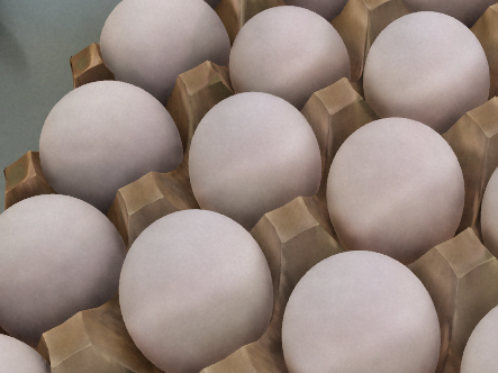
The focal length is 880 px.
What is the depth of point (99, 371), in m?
0.24
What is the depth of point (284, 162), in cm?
25.9
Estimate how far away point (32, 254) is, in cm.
24.3
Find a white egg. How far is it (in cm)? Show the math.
Location: (191, 302)
Edge pixels: (127, 327), (260, 248)
Size in pixels = √((260 − 127)² + (327 − 248)²) = 155 px
True size ≈ 4.2 cm
Depth = focal length × true size ÷ size in pixels = 880 × 4.2 ÷ 155 = 23.8 cm
